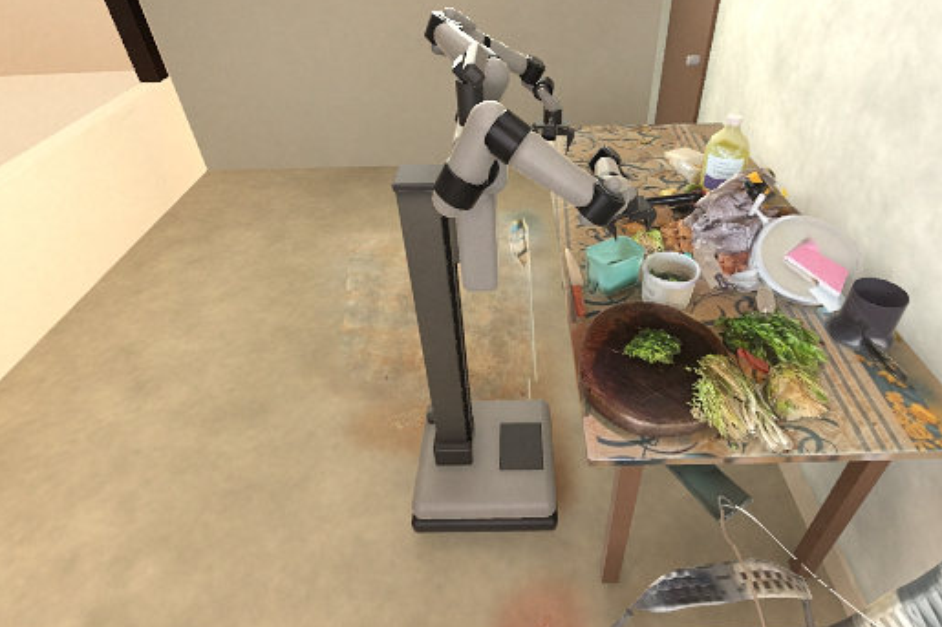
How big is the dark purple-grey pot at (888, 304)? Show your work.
Actual span ≈ 19.0 cm
Edge pixels: (854, 348), (880, 280)
Span in pixels = √((880 − 854)² + (348 − 280)²) = 73 px
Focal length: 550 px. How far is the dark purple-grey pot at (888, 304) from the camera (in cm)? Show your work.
Depth = focal length × actual span / span in pixels = 550 × 19.0 / 73 = 143.2 cm
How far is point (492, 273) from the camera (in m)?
1.358
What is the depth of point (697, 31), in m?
2.850
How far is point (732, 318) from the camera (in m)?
1.403
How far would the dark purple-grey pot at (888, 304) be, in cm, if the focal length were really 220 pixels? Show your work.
Depth = focal length × actual span / span in pixels = 220 × 19.0 / 73 = 57.3 cm
